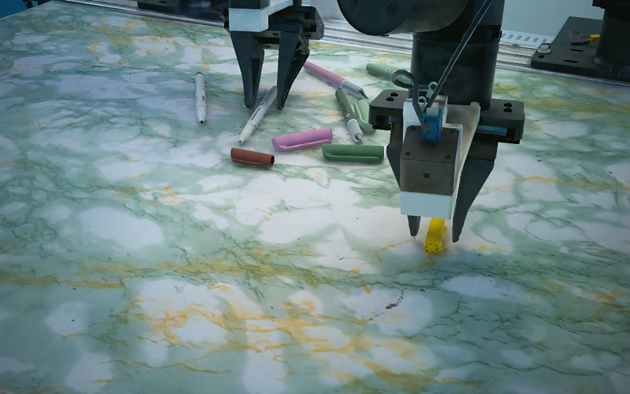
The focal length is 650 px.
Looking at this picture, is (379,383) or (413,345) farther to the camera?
(413,345)

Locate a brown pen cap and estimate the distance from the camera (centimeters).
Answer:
(251, 156), 59.7 centimeters

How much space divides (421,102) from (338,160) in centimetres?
17.4

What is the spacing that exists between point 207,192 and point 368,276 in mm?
175

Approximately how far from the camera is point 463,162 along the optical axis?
394mm

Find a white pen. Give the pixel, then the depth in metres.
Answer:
(248, 125), 0.652 metres

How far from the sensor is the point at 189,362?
0.399 metres

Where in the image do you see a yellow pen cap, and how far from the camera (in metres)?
(435, 243), 0.477 metres

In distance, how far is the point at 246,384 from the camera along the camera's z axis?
383 mm

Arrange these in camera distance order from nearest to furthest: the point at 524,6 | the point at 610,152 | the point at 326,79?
the point at 610,152, the point at 326,79, the point at 524,6

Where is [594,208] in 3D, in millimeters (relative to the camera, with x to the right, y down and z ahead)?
(227, 9, 531)

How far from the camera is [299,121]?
0.679 meters

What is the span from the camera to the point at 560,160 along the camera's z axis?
59.9 cm

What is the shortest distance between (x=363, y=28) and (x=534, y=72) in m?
0.473

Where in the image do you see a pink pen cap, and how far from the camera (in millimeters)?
[322, 135], 630 millimeters

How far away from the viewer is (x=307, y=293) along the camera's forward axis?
0.450 m

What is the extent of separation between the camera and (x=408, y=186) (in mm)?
371

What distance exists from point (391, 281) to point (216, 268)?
0.415ft

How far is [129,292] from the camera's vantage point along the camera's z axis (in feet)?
1.493

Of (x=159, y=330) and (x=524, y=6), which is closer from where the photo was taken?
(x=159, y=330)

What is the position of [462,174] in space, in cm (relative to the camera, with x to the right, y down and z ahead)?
(9.9, -1.5, 43.9)

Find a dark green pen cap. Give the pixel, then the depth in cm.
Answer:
[350,153], 60.1 cm
